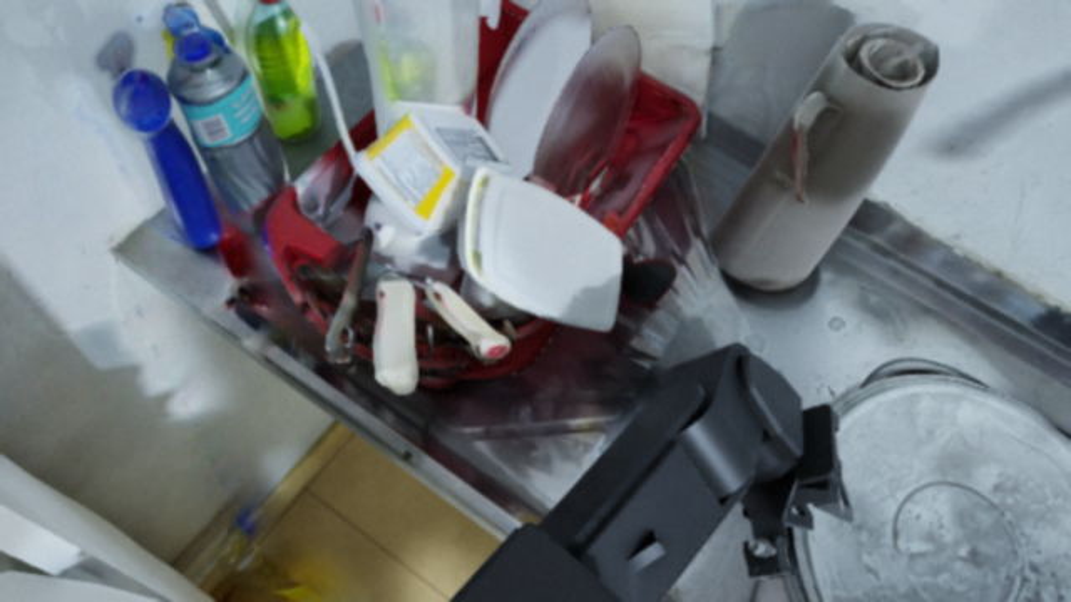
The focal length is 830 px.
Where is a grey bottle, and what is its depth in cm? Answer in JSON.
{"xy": [240, 139], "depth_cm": 72.6}
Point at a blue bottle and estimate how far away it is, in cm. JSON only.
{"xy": [178, 173], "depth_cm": 73.6}
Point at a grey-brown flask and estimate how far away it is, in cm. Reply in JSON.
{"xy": [842, 131], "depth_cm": 66.9}
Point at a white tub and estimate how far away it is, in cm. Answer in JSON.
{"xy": [512, 214], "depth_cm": 68.1}
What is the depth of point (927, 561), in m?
0.758
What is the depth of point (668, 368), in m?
0.617
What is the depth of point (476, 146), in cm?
73.8
